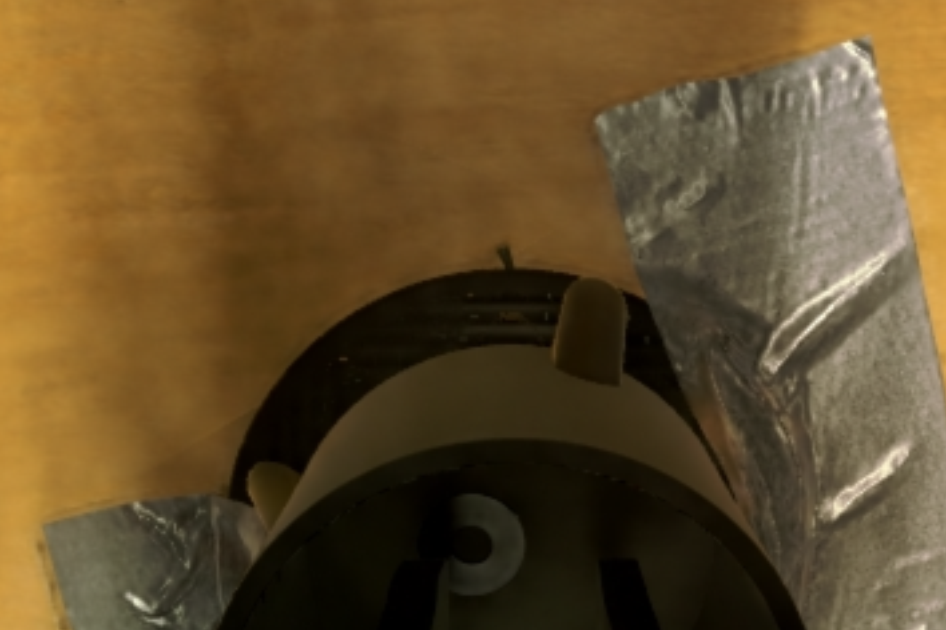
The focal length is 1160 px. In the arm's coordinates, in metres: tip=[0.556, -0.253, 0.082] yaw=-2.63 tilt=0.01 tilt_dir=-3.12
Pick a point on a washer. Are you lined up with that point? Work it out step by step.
Washer: at (498, 521)
Spot straight below the gripper: (520, 566)
Gap right in the picture ≈ -0.003 m
Gap up in the picture ≈ 0.009 m
Picture right, in the arm's axes = (cos(yaw), sin(yaw)) = (cos(-2.63), sin(-2.63)) = (-0.872, -0.490)
Picture up, in the arm's axes = (-sin(yaw), cos(yaw)) = (0.490, -0.872)
Move = gap right × picture right + gap up × picture up = -0.003 × (-0.872, -0.490) + 0.009 × (0.490, -0.872) = (0.007, -0.006) m
New position = tip + move = (0.556, -0.253) + (0.007, -0.006) = (0.563, -0.259) m
Distance to move = √(0.007² + (-0.006)²) = 0.009 m
Lined up (within 0.02 m)? 0.009 < 0.02, so yes
